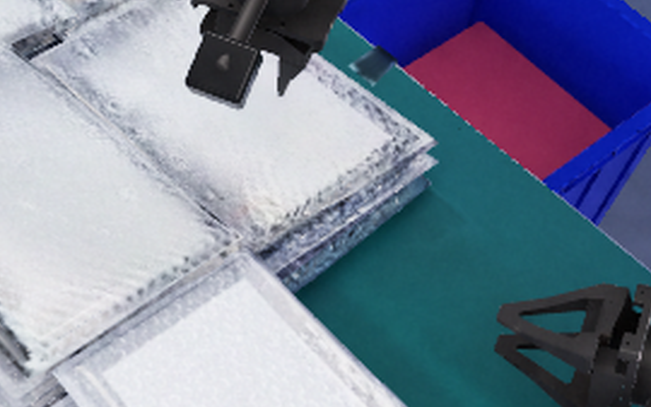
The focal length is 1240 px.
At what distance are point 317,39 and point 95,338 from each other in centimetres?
26.3

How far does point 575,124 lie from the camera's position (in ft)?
5.940

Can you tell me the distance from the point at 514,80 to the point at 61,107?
101.3 centimetres

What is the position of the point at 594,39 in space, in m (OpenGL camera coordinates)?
(0.381, 0.232, -1.786)

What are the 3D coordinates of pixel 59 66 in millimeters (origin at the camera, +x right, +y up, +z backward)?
(-220, 113, -1017)

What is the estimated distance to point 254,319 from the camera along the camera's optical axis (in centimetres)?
89.0

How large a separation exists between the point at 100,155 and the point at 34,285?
12.6 centimetres

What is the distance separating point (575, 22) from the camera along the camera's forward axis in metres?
1.798

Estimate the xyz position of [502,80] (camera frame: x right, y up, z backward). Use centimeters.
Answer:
(26.0, 18.1, -184.3)

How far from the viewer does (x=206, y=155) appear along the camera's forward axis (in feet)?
3.208

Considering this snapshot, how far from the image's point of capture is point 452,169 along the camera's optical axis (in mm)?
1091

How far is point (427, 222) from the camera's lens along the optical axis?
105.4cm

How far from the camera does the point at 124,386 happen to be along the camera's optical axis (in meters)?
0.836

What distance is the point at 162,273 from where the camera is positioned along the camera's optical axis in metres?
0.877

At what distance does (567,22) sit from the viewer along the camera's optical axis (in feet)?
5.935

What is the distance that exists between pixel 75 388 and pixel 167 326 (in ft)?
0.261

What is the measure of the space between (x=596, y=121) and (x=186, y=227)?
105.0 cm
